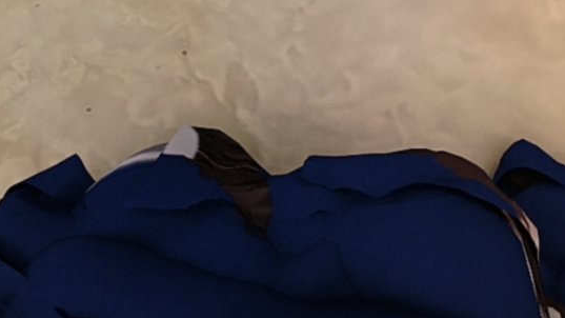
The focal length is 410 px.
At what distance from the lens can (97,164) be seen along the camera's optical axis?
0.188 meters

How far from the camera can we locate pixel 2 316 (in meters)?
0.121

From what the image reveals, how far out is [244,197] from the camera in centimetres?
9.9

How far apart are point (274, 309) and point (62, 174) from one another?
8.6cm

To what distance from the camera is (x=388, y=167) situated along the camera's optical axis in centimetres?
9.6

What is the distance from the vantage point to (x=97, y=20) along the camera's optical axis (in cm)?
21.0

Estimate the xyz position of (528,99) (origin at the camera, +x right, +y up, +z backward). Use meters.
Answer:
(0.112, 0.027, -0.188)

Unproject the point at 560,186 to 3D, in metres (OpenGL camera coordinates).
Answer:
(0.096, -0.010, -0.143)

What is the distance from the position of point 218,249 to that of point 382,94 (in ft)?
0.412

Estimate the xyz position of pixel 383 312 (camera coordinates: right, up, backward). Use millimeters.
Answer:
(20, -31, -84)

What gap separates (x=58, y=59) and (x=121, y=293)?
0.161m

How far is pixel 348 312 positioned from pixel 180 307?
3.4cm

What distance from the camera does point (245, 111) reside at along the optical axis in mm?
192

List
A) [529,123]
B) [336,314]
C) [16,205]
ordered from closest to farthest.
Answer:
[336,314] → [16,205] → [529,123]

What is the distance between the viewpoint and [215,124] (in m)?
0.191

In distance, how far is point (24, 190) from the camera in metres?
0.134

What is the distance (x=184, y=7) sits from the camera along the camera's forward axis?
8.25 inches

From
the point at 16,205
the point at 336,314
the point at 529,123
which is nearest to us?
the point at 336,314

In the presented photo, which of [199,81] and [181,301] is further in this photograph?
[199,81]

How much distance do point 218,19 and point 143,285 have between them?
15.4 centimetres
